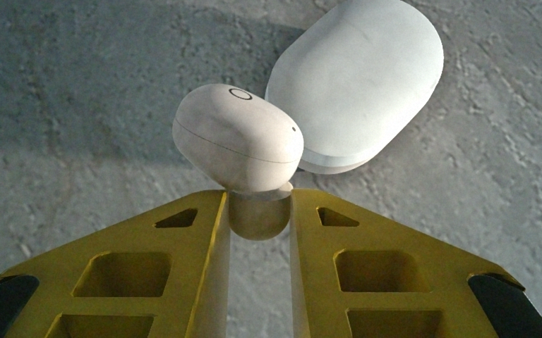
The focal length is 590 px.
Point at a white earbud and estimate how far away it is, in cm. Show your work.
Location: (272, 147)
Endpoints: (203, 85), (290, 216)
Size in pixels = √((290 − 203)² + (216 − 85)²) = 157 px
True size ≈ 2.6 cm
Depth = focal length × true size ÷ size in pixels = 590 × 2.6 ÷ 157 = 9.8 cm
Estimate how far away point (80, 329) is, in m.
0.067
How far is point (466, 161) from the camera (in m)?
0.194
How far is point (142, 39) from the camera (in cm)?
20.0
